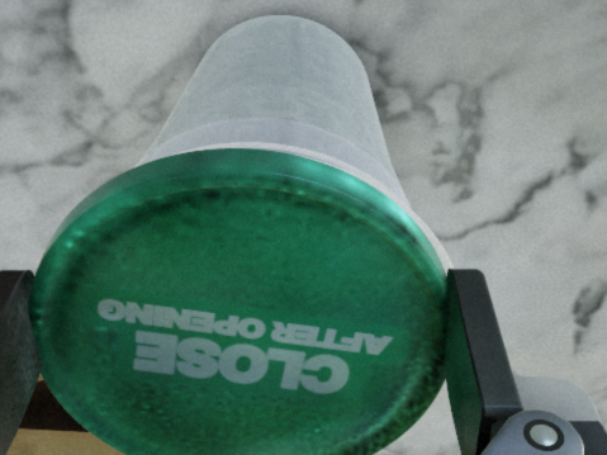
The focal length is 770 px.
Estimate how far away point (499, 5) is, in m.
0.26
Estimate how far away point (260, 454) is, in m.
0.17
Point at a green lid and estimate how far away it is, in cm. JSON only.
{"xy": [166, 341], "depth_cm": 15.5}
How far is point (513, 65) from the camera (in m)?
0.27
